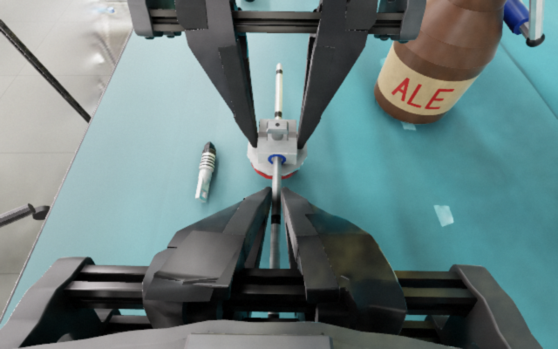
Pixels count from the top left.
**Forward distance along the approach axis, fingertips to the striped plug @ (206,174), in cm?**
3.9 cm ahead.

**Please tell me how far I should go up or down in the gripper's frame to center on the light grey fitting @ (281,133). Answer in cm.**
Shift 2.9 cm up.

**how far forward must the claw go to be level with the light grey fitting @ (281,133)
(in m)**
0.028 m or so.

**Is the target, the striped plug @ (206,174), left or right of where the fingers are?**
Hmm, left.

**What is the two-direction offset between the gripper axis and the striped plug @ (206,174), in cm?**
It's 5.8 cm left and 1.1 cm down in the gripper's frame.

